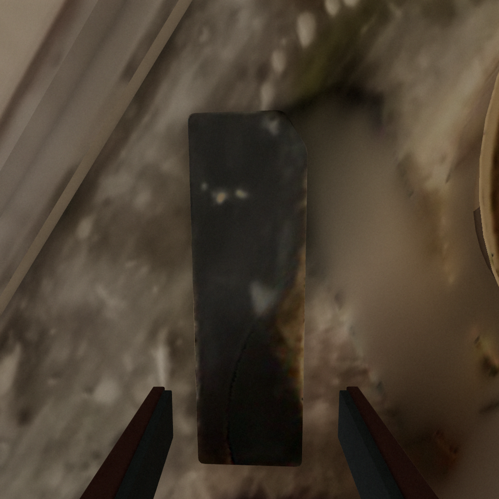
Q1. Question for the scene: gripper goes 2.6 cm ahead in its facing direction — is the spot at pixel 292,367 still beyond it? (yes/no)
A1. No.

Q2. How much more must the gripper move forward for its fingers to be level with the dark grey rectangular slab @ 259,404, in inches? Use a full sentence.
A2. Measured along the approach axis, the fingertips are short of the dark grey rectangular slab @ 259,404 by 0.5 in.

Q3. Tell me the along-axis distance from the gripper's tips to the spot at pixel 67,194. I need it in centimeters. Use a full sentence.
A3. The remaining forward travel before the fingers are even with the spot at pixel 67,194 is 1.1 cm.

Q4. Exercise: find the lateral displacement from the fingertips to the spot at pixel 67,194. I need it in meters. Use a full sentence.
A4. The sideways correction needed to align the end effector with the spot at pixel 67,194 is 0.074 m left.

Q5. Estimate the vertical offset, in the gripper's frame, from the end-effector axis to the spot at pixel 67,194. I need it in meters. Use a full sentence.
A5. The TCP, moving up or down in the gripper's own frame to center on the spot at pixel 67,194, needs to go 0.082 m up.

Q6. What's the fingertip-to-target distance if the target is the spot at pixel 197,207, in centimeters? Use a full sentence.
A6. Distance from the claw tips to the spot at pixel 197,207 is estimated at 8.1 cm.

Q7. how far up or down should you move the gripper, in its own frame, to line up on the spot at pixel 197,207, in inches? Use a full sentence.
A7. The TCP, moving up or down in gripper coordinates to center on the spot at pixel 197,207, needs to go 3.0 in up.

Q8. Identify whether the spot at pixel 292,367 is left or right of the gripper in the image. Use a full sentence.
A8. Relative to my fingers, the spot at pixel 292,367 is on my right.

